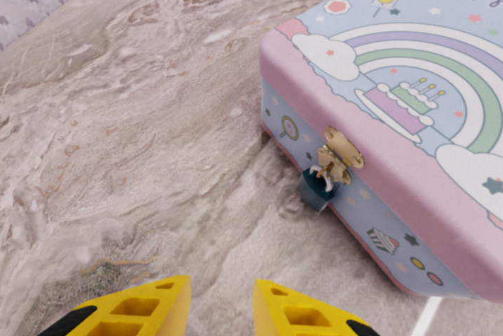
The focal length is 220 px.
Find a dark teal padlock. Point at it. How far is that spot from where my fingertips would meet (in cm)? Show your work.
Where the fingertips would meet: at (222, 289), depth ≈ 9.2 cm
Dark teal padlock: at (315, 186), depth ≈ 14.4 cm
Ahead = object depth - fingertip depth = 14.4 - 9.2 = 5.2 cm
Right of the fingertips ≈ 5.9 cm
Down from the fingertips ≈ -4.2 cm
Distance = √(ahead² + right² + down²) = √(5.2² + 5.9² + (-4.2)²) = 8.9 cm
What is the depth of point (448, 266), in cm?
9.0
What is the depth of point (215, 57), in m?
0.244
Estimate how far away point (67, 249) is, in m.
0.183
